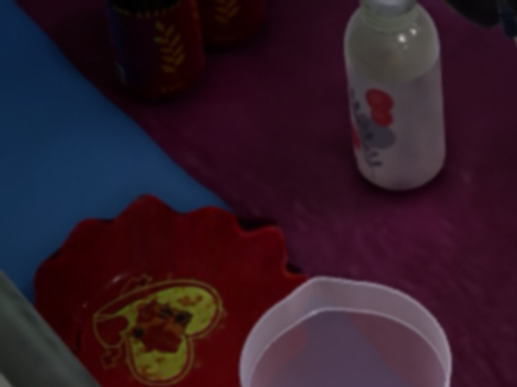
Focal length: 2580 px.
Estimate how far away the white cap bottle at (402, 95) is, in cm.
179.5
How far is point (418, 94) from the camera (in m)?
1.77
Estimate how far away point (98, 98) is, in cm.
190.5
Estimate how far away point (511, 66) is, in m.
1.92
